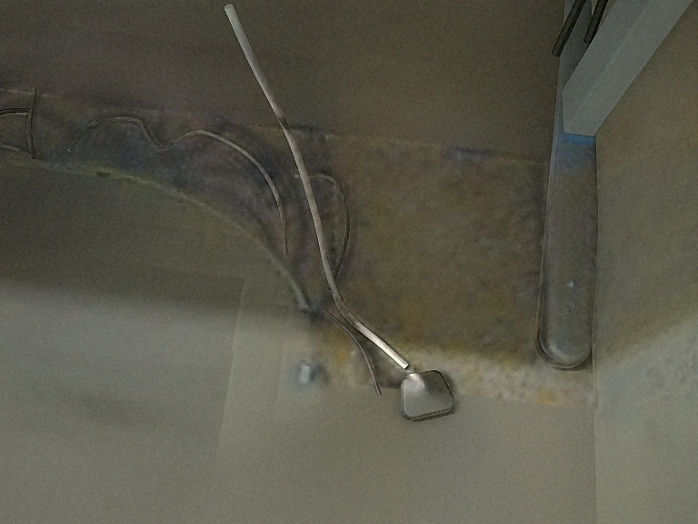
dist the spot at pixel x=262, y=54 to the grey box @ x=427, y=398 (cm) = 60
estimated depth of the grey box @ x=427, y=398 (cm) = 91
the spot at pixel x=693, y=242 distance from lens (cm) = 77
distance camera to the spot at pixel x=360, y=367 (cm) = 95
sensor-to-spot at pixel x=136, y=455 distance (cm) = 88
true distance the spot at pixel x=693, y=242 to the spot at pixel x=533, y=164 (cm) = 36
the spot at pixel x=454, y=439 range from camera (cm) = 92
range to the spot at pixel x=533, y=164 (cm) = 110
